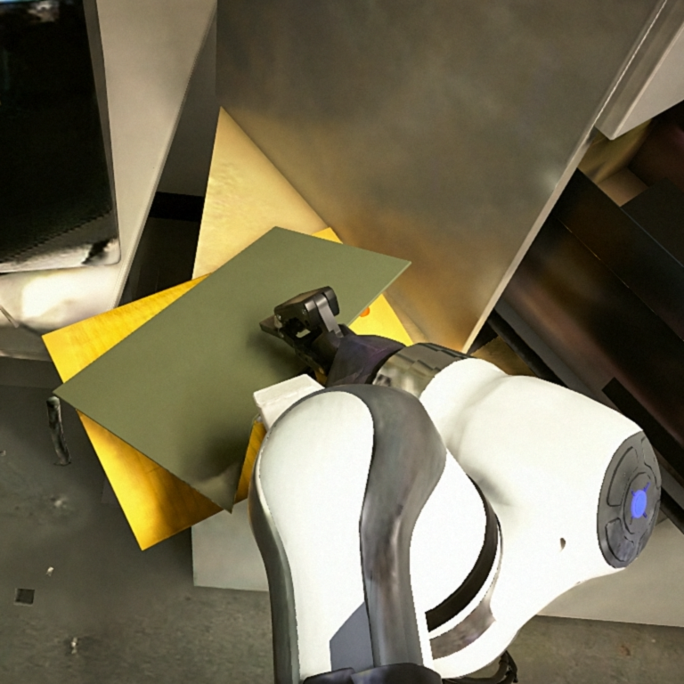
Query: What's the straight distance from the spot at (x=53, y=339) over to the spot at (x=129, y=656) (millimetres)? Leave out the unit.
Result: 904
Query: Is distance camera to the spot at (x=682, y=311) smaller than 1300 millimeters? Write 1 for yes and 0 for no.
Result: 1
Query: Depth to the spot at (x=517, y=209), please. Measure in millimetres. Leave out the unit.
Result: 623
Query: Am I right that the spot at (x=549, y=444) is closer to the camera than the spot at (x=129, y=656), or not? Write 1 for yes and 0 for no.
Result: 1
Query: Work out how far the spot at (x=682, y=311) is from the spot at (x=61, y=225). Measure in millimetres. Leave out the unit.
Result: 691
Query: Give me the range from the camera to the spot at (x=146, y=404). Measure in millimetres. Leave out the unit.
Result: 670
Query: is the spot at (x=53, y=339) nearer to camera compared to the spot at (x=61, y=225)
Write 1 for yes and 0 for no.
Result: 1
